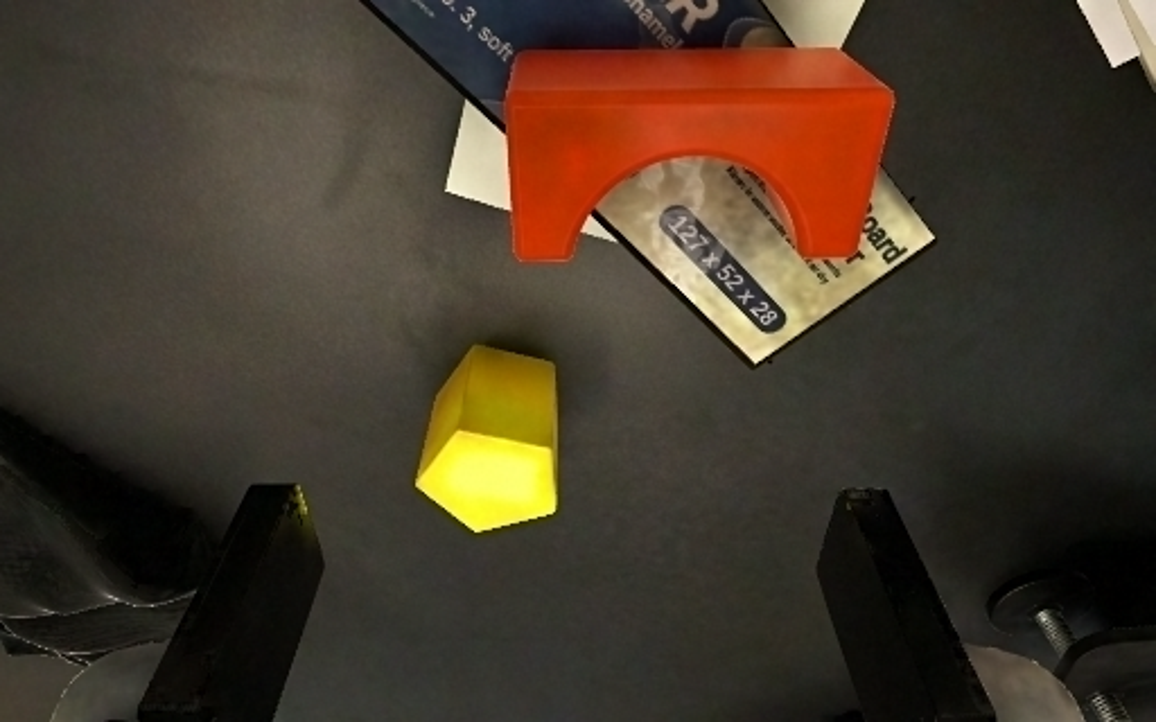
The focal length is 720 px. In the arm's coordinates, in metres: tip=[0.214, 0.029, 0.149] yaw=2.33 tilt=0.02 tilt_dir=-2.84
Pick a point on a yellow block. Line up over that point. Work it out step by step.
Yellow block: pixel (475, 441)
Going straight down, the gripper lands at: (570, 236)
Gap right in the picture ≈ -0.026 m
Gap up in the picture ≈ -0.040 m
Picture right, in the arm's axes = (cos(yaw), sin(yaw)) = (cos(2.33), sin(2.33)) = (-0.688, 0.725)
Picture up, in the arm's axes = (-sin(yaw), cos(yaw)) = (-0.725, -0.688)
Move = gap right * picture right + gap up * picture up = -0.026 * (-0.688, 0.725) + (-0.040) * (-0.725, -0.688) = (0.047, 0.009) m
Goal = tip + move = (0.214, 0.029) + (0.047, 0.009) = (0.261, 0.038) m
Distance to move = sqrt(0.047^2 + 0.009^2) = 0.048 m
Lined up before the move (within 0.02 m)? 0.048 >= 0.02, so no
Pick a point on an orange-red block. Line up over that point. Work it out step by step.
Orange-red block: pixel (579, 116)
Going straight down, the gripper lands at: (570, 236)
Gap right in the picture ≈ 0.001 m
Gap up in the picture ≈ 0.055 m
Picture right, in the arm's axes = (cos(yaw), sin(yaw)) = (cos(2.33), sin(2.33)) = (-0.688, 0.725)
Picture up, in the arm's axes = (-sin(yaw), cos(yaw)) = (-0.725, -0.688)
Move = gap right * picture right + gap up * picture up = 0.001 * (-0.688, 0.725) + 0.055 * (-0.725, -0.688) = (-0.041, -0.037) m
Goal = tip + move = (0.214, 0.029) + (-0.041, -0.037) = (0.173, -0.008) m
Distance to move = sqrt((-0.041)^2 + (-0.037)^2) = 0.055 m
Lined up before the move (within 0.02 m)? 0.055 >= 0.02, so no
